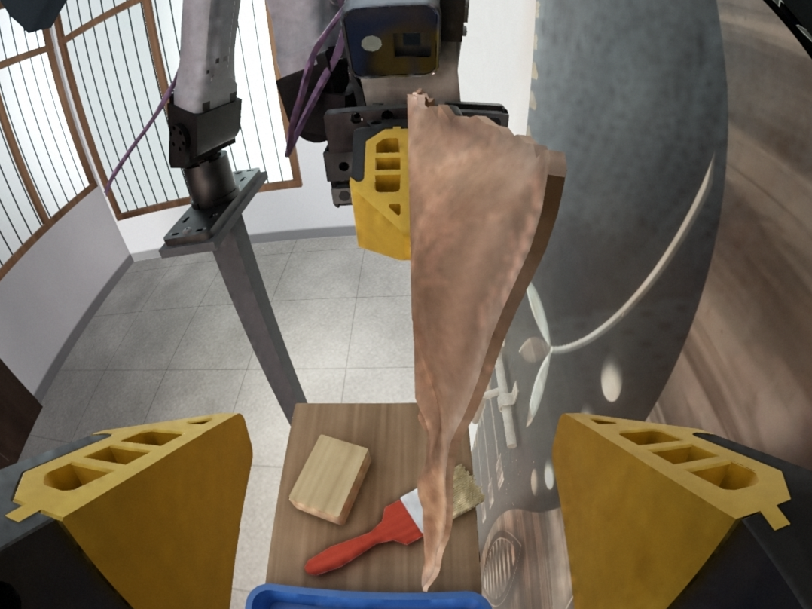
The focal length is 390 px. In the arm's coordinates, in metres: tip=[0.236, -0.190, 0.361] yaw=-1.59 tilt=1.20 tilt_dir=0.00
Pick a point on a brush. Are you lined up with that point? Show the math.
Brush: at (399, 527)
Going straight down, the gripper lands at: (416, 592)
Error right in the picture: about -0.017 m
Error up in the picture: about 0.068 m
Picture right, in the arm's axes = (cos(yaw), sin(yaw)) = (cos(-1.59), sin(-1.59)) = (-0.019, -1.000)
Picture up, in the arm's axes = (-sin(yaw), cos(yaw)) = (1.000, -0.019)
Move = error right * picture right + error up * picture up = -0.017 * (-0.019, -1.000) + 0.068 * (1.000, -0.019) = (0.068, 0.016) m
Goal = tip + move = (0.236, -0.190) + (0.068, 0.016) = (0.304, -0.174) m
Length of the move = sqrt(0.068^2 + 0.016^2) = 0.070 m
Lined up (within 0.02 m)? 0.070 >= 0.02, so no
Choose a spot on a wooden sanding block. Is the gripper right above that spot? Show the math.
Wooden sanding block: at (329, 499)
Going straight down, the gripper lands at: (416, 592)
Error right in the picture: about -0.090 m
Error up in the picture: about 0.092 m
Picture right, in the arm's axes = (cos(yaw), sin(yaw)) = (cos(-1.59), sin(-1.59)) = (-0.019, -1.000)
Picture up, in the arm's axes = (-sin(yaw), cos(yaw)) = (1.000, -0.019)
Move = error right * picture right + error up * picture up = -0.090 * (-0.019, -1.000) + 0.092 * (1.000, -0.019) = (0.094, 0.088) m
Goal = tip + move = (0.236, -0.190) + (0.094, 0.088) = (0.330, -0.102) m
Length of the move = sqrt(0.094^2 + 0.088^2) = 0.129 m
Lined up (within 0.02 m)? 0.129 >= 0.02, so no
